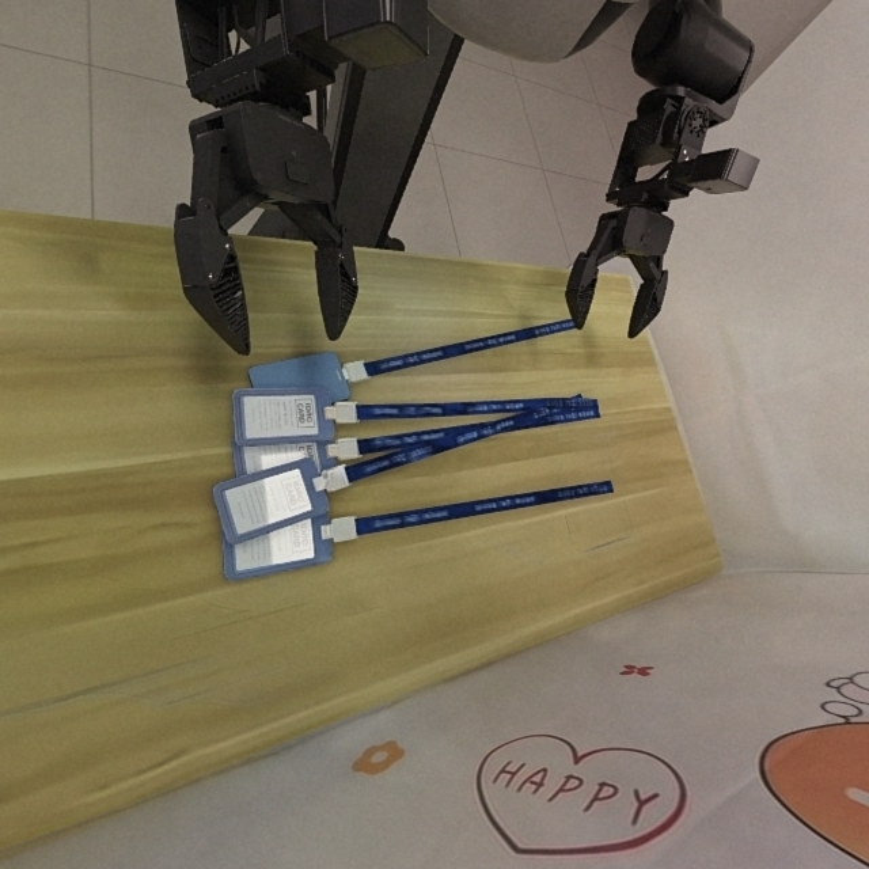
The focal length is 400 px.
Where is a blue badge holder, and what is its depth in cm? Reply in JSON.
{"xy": [304, 403], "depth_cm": 48.9}
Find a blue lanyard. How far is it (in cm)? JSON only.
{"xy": [437, 433], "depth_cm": 55.6}
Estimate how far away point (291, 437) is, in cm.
47.2
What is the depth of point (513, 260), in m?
1.771
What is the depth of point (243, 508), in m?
0.434
